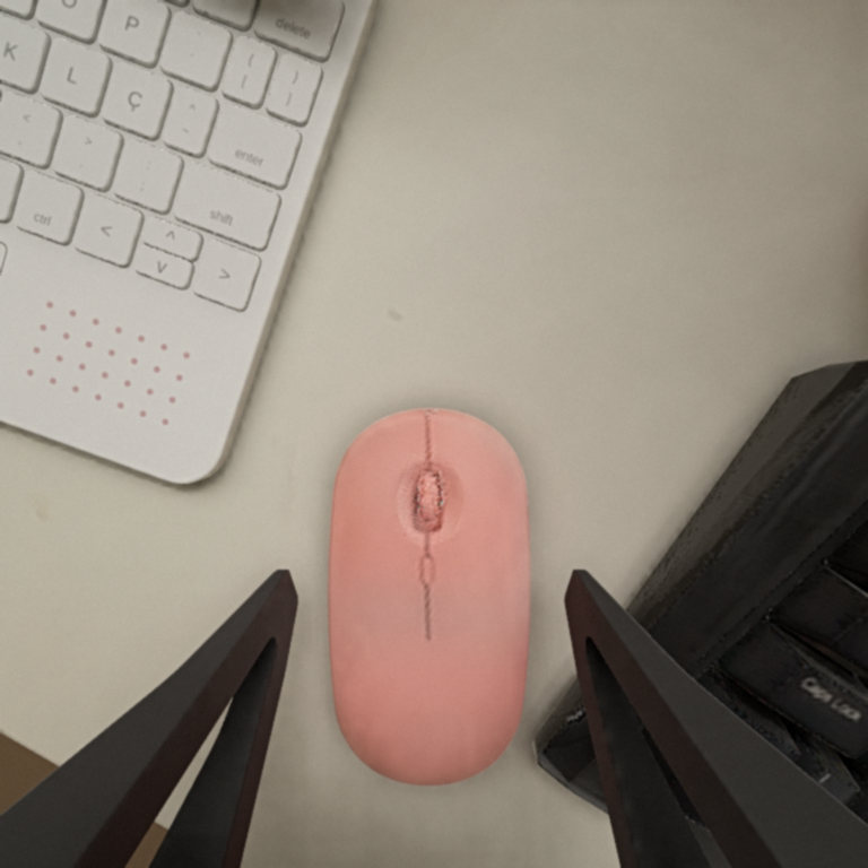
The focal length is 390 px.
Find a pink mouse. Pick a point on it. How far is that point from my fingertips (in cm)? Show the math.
Where the fingertips would meet: at (431, 583), depth ≈ 10.3 cm
Pink mouse: at (428, 486), depth ≈ 10.3 cm
Ahead = object depth - fingertip depth = 10.3 - 10.3 = 0.0 cm
Right of the fingertips ≈ -0.1 cm
Down from the fingertips ≈ -2.6 cm
Total distance = sqrt(ahead^2 + right^2 + down^2) = sqrt(0.0^2 + (-0.1)^2 + (-2.6)^2) = 2.6 cm
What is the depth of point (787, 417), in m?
0.11
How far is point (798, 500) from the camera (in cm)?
9.8
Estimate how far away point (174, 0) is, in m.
0.11
